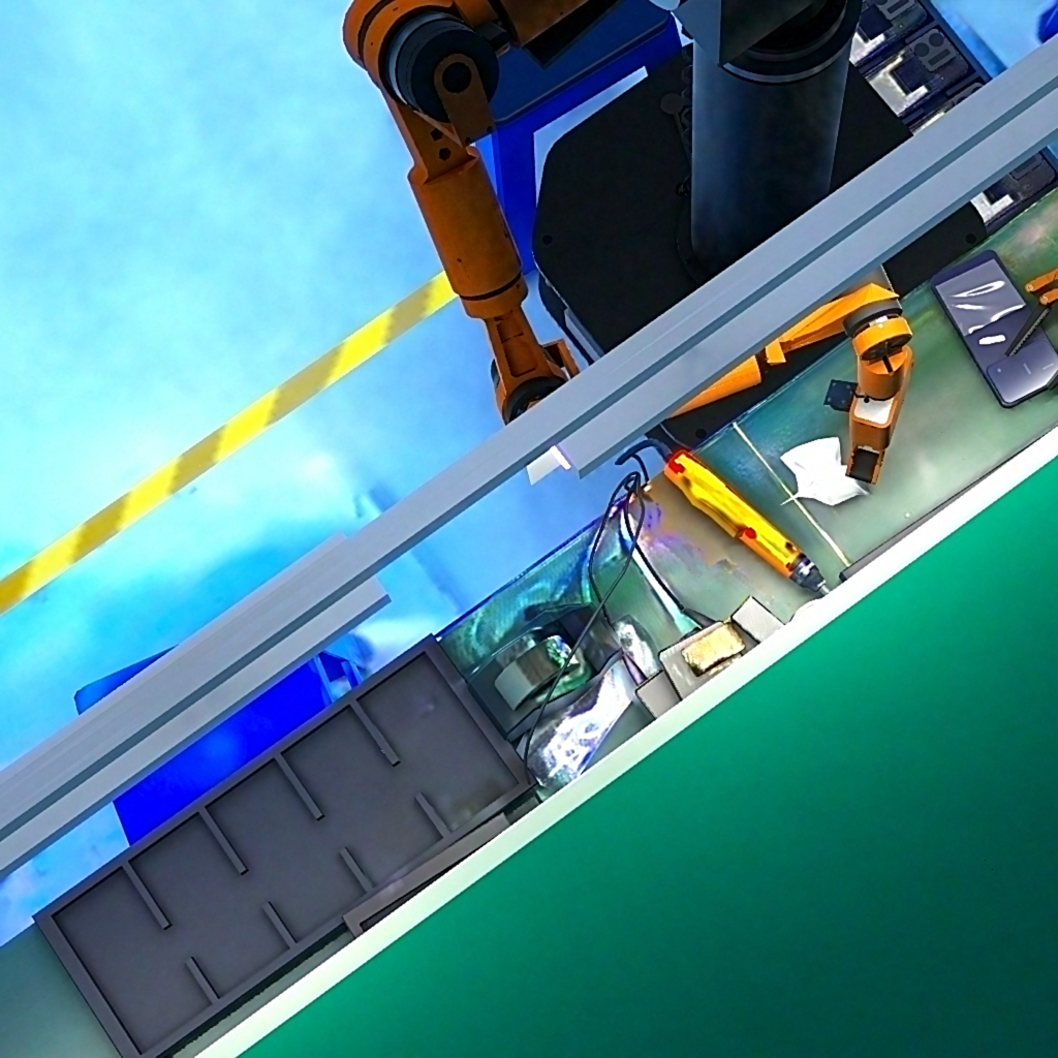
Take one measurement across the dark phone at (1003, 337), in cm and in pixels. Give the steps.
Physical size ≈ 16.3 cm
Edge pixels: (959, 263), (1038, 394)
Apparent size = sqrt((1038 - 959)^2 + (394 - 263)^2) = 153 px
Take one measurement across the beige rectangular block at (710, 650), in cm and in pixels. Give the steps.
Physical size ≈ 5.8 cm
Edge pixels: (688, 664), (738, 634)
Apparent size = sqrt((738 - 688)^2 + (664 - 634)^2) = 58 px
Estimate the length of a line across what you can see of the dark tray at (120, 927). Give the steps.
Physical size ≈ 48.6 cm
Edge pixels: (83, 997), (484, 712)
Apparent size = sqrt((484 - 83)^2 + (997 - 712)^2) = 492 px
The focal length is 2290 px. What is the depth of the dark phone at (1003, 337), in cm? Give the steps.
Distance = focal length * physical size / apparent size = 2290 * 16.3 / 153 = 244.0 cm
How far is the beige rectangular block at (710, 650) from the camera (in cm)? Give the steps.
Distance = focal length * physical size / apparent size = 2290 * 5.8 / 58 = 229.0 cm
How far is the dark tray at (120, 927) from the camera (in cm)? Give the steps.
Distance = focal length * physical size / apparent size = 2290 * 48.6 / 492 = 226.2 cm
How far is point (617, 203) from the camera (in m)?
2.802
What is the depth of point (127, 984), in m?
2.272
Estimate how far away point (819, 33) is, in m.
2.149
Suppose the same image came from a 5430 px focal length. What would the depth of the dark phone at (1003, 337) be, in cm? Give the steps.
Distance = focal length * physical size / apparent size = 5430 * 16.3 / 153 = 578.5 cm
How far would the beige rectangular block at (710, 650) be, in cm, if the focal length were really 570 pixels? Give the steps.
Distance = focal length * physical size / apparent size = 570 * 5.8 / 58 = 57.0 cm
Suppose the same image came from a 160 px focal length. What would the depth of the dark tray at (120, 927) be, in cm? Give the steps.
Distance = focal length * physical size / apparent size = 160 * 48.6 / 492 = 15.8 cm
